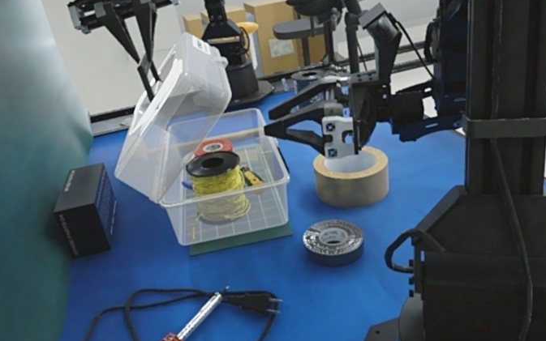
Estimate, in the real 3D scene, the distance from the black box at <81, 228> to the electrical tape roll at <347, 245>.
0.366m
Please report the distance between the lens and the clear tool box at <190, 87>.
0.532m
Which is farther out, the spot at <509, 195> or the black box at <81, 228>?
the black box at <81, 228>
Estimate the distance that separates the spot at <412, 143> and the clear tool box at <190, 87>.
0.462m
How far is the green cutting mat at <272, 235> from where the picture was taken?
0.633m
Find the distance between the spot at <425, 181> and the green cutting mat at <272, 235>.
0.258m
Please report how much more distance separates the camera from the spot at <412, 143> than from the electrical tape roll at <347, 245>.
0.267m
